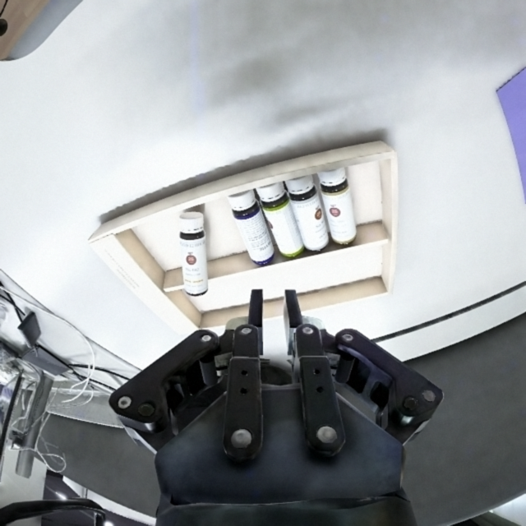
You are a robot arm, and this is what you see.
How big a vertical shift, in the gripper frame, aims the gripper at the spot at pixel (525, 207)? Just 65 millimeters up.
Point the gripper at the spot at pixel (336, 233): going by the camera picture, up or down? Up.
How far is the spot at pixel (278, 304) from the fingertips, broken down into sideways, up-down and forward-back? 12 millimeters to the right, 92 millimeters down and 134 millimeters forward to reach the spot at pixel (278, 304).
Straight-line distance, gripper fingertips to the white bottle at (195, 287)? It's 105 millimeters.
how far left-right is the spot at pixel (525, 207) relative to the hand Should be 329 millimeters to the right.
how far do the fingers have to go forward to get to the spot at pixel (336, 233) That'd be 76 millimeters.
Say whether the arm needs to shift left or right to align with the spot at pixel (336, 233). Easy: right.
